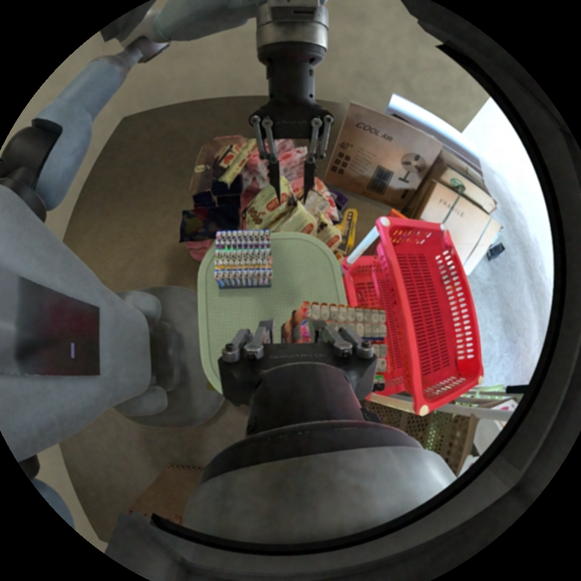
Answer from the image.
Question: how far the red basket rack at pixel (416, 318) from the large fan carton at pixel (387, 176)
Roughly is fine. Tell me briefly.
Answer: approx 99 centimeters

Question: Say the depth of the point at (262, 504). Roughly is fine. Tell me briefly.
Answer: Around 2 centimeters.

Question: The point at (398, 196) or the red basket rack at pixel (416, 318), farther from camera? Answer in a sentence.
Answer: The more distant is the point at (398, 196).

